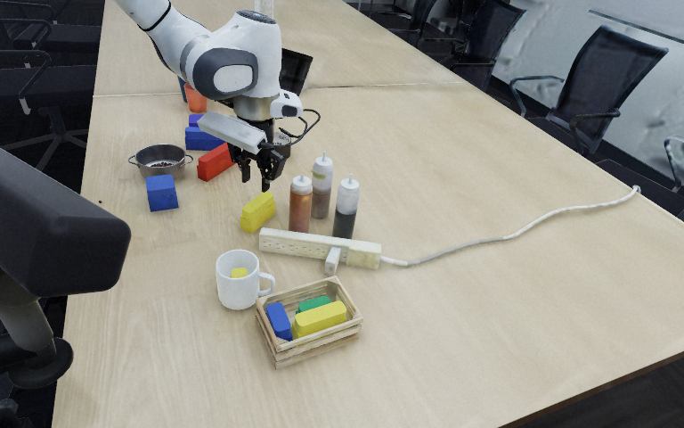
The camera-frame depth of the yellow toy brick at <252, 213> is 93.7 centimeters.
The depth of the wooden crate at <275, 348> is 67.9 centimeters.
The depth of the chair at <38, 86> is 208.2 centimeters.
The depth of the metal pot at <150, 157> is 112.5 centimeters.
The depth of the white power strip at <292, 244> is 90.3 centimeters.
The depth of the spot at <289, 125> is 141.9 centimeters.
